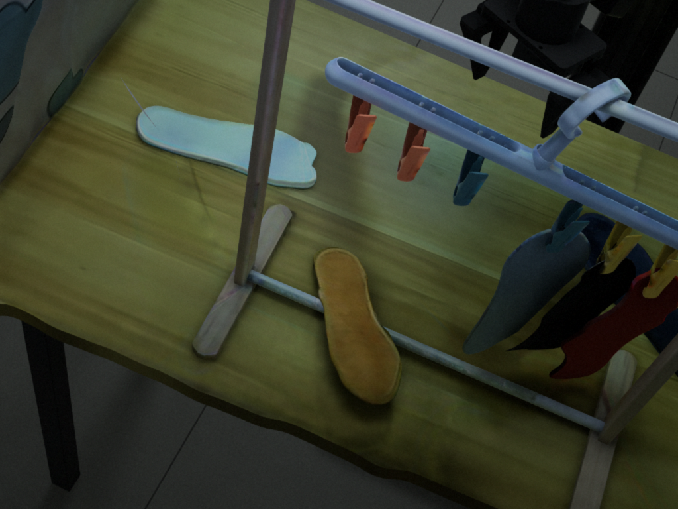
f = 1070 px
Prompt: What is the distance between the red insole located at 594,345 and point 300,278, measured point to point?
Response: It's about 32.9 centimeters.

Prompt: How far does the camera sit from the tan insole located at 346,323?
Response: I'd say 113.2 centimeters.

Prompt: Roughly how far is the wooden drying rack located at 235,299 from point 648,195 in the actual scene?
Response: ~54.7 centimeters

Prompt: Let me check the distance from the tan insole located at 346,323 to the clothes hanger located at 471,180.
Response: Roughly 32.9 centimeters in a straight line.

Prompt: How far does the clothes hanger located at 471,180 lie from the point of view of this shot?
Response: It's about 84.7 centimeters away.

